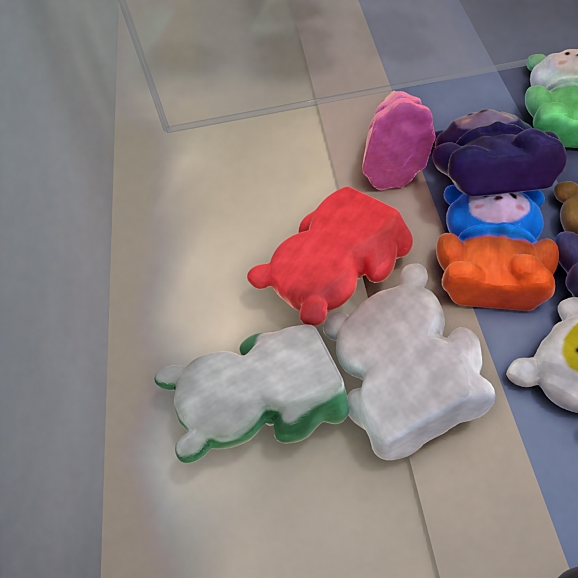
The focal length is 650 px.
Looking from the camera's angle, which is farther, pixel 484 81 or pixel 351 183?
pixel 484 81

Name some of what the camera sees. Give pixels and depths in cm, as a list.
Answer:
- pink toy [394,150]: 24.4 cm

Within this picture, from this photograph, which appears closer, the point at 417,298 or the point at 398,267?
the point at 417,298

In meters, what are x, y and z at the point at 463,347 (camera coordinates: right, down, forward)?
(0.050, 0.017, 0.186)

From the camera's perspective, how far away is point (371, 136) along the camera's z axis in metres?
0.240

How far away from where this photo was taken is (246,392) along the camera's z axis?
191mm

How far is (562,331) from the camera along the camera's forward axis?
0.647 feet

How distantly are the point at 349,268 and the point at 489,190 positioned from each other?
0.191 ft

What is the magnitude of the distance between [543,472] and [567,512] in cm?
1.2

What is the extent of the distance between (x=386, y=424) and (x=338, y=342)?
3.5 cm

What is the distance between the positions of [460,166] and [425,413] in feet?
0.293

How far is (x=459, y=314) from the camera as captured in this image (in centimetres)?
22.1

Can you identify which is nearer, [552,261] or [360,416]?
[360,416]

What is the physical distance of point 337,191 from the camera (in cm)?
23.7

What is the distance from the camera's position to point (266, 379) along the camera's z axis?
193mm

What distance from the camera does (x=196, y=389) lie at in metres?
0.195

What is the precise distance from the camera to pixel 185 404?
0.192 meters

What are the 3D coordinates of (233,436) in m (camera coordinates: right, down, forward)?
(-0.016, 0.042, 0.184)
